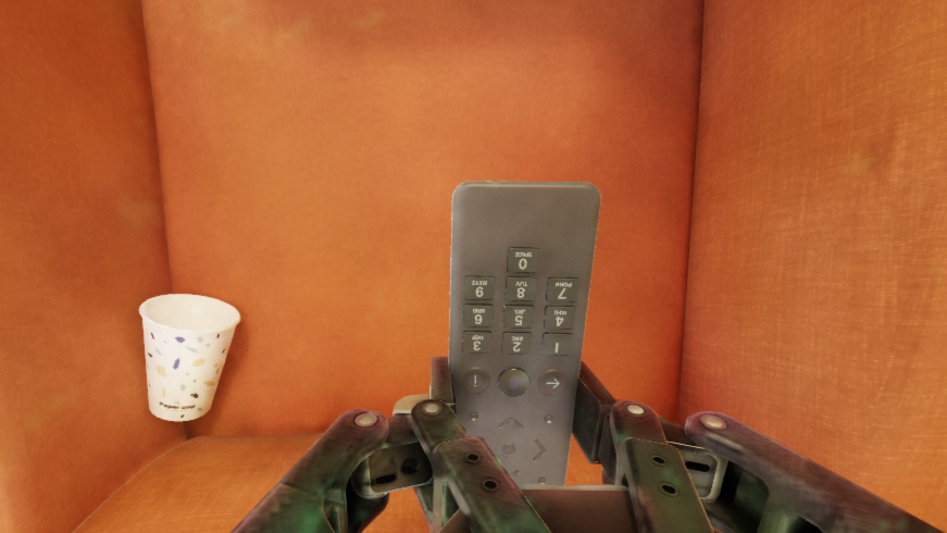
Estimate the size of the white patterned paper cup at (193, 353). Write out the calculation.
Actual size ≈ 12.8 cm
Opposite edges: (188, 294), (200, 416)
Size in the image = √((200 - 188)² + (416 - 294)²) = 123 px
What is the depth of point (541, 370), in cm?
14.8
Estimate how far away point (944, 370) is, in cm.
24.7
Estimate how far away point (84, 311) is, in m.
0.369
